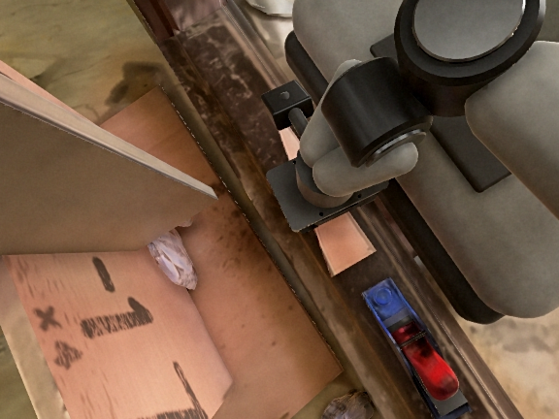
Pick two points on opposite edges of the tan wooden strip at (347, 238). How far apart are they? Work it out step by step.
True size ≈ 5.4 cm
Opposite edges: (322, 253), (361, 230)
Apparent size = √((361 − 322)² + (253 − 230)²) = 45 px
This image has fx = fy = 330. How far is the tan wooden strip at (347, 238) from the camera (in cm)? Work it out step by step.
Distance from the camera = focal length × true size / apparent size = 330 × 5.4 / 45 = 39.6 cm
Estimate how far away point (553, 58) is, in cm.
14.4
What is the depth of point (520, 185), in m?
0.333
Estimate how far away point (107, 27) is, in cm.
63.6
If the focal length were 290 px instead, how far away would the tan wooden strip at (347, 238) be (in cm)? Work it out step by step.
Distance from the camera = focal length × true size / apparent size = 290 × 5.4 / 45 = 34.8 cm
